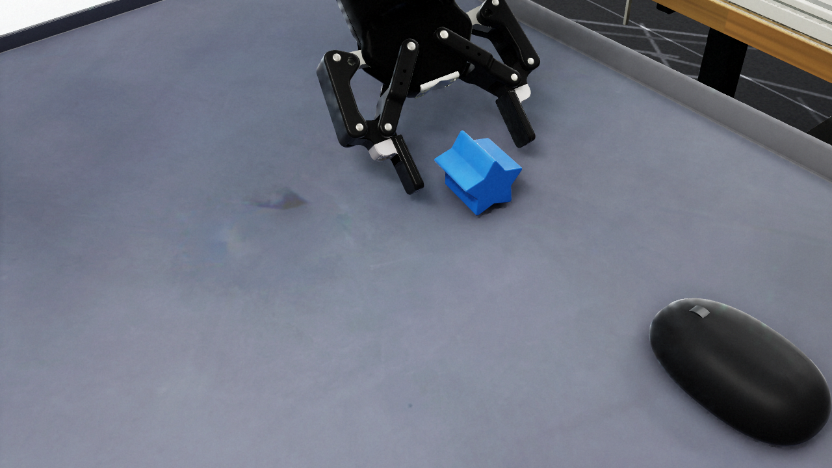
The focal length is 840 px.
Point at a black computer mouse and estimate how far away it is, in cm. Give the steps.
Location: (762, 364)
Edge pixels: (709, 412), (770, 327)
Size in pixels = sqrt((770 - 709)**2 + (412 - 327)**2) = 105 px
Physical size ~ 5.6 cm
Depth = focal length * physical size / size in pixels = 840 * 5.6 / 105 = 44.8 cm
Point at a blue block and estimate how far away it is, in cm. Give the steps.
Location: (470, 164)
Edge pixels: (451, 147), (510, 201)
Size in pixels = sqrt((510 - 451)**2 + (201 - 147)**2) = 80 px
Physical size ~ 5.3 cm
Depth = focal length * physical size / size in pixels = 840 * 5.3 / 80 = 55.6 cm
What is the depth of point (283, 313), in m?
0.496
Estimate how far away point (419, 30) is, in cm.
56.2
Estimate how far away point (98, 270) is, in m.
0.527
